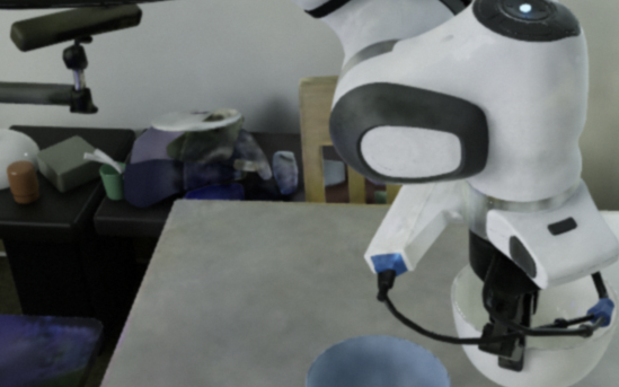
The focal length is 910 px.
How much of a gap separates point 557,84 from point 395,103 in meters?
0.105

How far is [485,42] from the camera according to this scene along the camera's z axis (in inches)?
22.95

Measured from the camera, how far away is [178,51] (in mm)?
2175

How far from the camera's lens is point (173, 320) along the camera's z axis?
1143mm

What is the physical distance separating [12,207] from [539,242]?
1.547 metres

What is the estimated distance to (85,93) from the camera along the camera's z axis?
1202mm

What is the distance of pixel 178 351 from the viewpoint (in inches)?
43.07

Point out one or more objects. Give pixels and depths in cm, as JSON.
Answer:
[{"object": "plate", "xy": [187, 120], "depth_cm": 198.0}, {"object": "small jar", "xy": [21, 186], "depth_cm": 194.1}]

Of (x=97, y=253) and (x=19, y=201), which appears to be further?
(x=97, y=253)

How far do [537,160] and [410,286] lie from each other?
1.924ft

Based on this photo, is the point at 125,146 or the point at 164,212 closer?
the point at 164,212

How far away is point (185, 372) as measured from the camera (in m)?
1.062

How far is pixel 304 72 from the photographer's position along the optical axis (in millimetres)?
2167

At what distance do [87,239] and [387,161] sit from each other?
1.552 m

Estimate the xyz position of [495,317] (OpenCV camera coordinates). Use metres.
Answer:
(0.131, 0.087, 0.639)

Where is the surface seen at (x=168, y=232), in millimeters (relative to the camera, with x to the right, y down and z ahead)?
(-205, 57, 1313)

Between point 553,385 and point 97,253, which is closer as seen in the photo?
point 553,385

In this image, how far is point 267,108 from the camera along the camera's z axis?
222.9 centimetres
